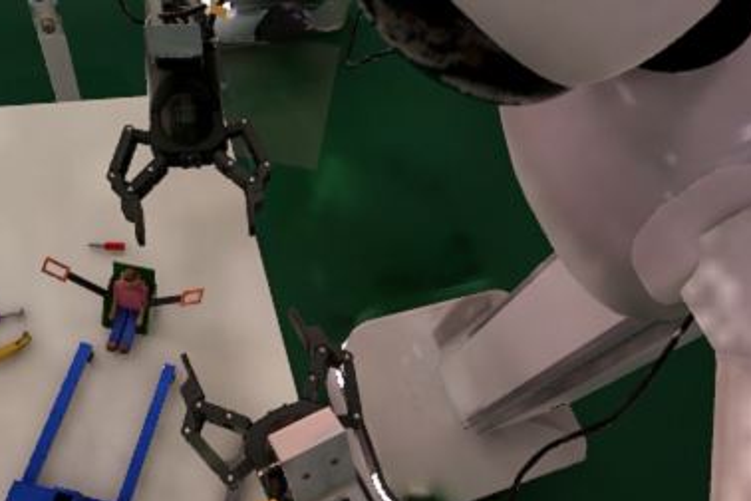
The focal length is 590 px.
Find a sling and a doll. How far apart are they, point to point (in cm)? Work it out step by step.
Sling: at (155, 303), depth ≈ 87.8 cm
Doll: at (132, 297), depth ≈ 89.0 cm
Difference across the image ≈ 4.0 cm
Depth difference = 89.0 - 87.8 = 1.2 cm
Total distance = √(difference across the image² + depth difference²) = √(4.0² + 1.2²) = 4.2 cm
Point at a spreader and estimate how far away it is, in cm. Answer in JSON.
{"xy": [18, 311], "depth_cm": 88.3}
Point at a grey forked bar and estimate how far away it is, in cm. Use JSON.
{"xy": [231, 498], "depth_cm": 81.1}
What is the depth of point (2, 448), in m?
0.81
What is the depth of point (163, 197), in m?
1.03
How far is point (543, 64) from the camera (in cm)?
29.4
